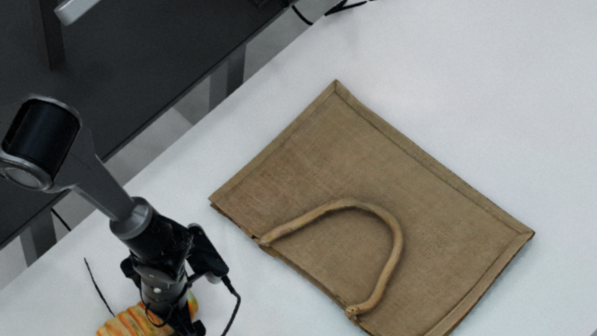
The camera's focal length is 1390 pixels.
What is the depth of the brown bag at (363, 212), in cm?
208.5
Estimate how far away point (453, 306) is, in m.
2.01
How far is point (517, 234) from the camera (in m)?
2.07
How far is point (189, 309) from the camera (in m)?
1.95
